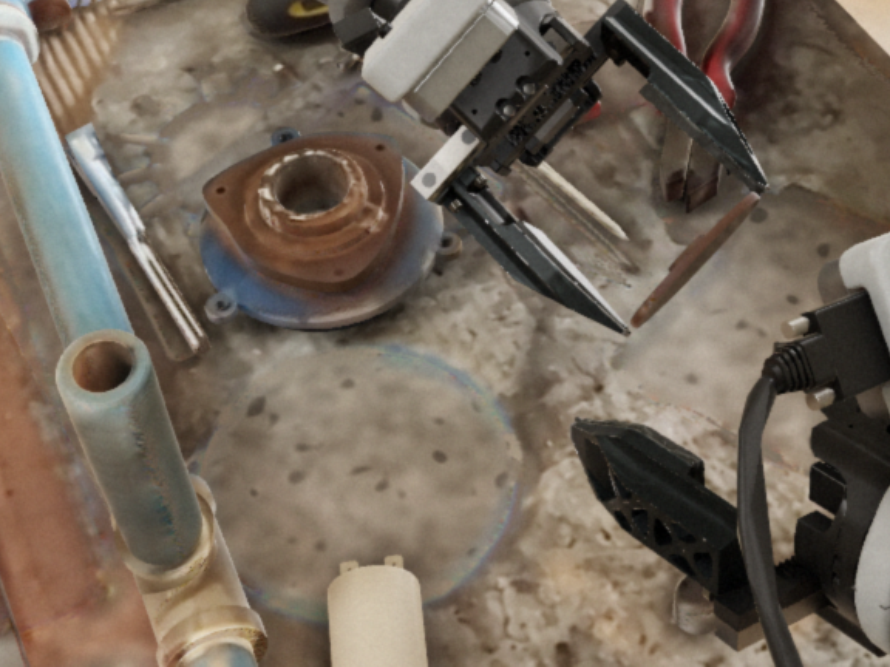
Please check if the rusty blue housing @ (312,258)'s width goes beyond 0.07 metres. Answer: Yep
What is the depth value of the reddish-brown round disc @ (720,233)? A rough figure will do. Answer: It's 0.55 metres away.
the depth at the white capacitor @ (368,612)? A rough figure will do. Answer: 0.59 metres from the camera.
